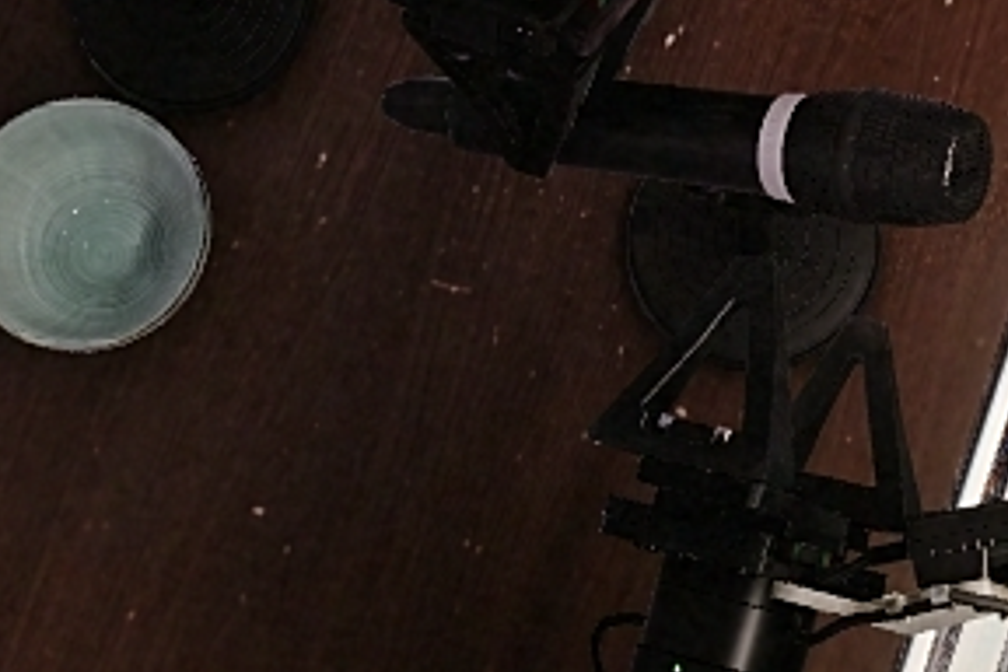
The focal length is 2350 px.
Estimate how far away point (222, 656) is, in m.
1.036
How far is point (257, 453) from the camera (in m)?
1.049
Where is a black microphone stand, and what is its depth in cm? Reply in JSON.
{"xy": [201, 29], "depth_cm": 105.8}
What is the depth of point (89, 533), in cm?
104.6
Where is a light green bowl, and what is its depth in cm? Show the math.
Pixel: (99, 187)
Edge pixels: (80, 98), (80, 352)
Span in the image = 352 - 98 = 254 px
True span ~ 11.1 cm
Depth = focal length * true span / span in the image = 2350 * 11.1 / 254 = 102.7 cm
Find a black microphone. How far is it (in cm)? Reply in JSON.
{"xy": [890, 173], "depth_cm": 75.4}
